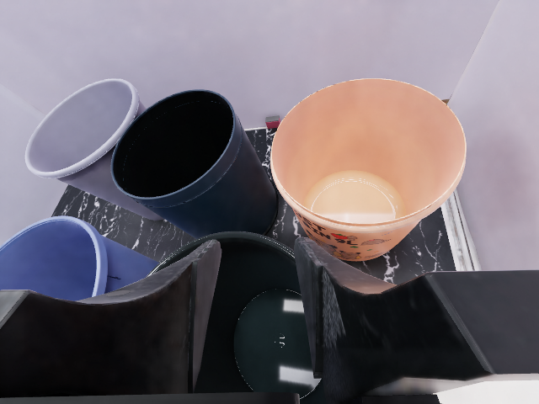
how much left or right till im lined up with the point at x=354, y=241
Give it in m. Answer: 0.125 m to the right
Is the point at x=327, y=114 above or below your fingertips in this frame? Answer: above
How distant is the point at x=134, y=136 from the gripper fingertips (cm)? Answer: 40.9 cm
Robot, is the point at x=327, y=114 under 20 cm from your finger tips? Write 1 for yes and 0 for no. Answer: 0
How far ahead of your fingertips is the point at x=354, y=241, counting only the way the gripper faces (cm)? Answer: 9.7 cm
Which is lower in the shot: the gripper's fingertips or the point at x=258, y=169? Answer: the gripper's fingertips
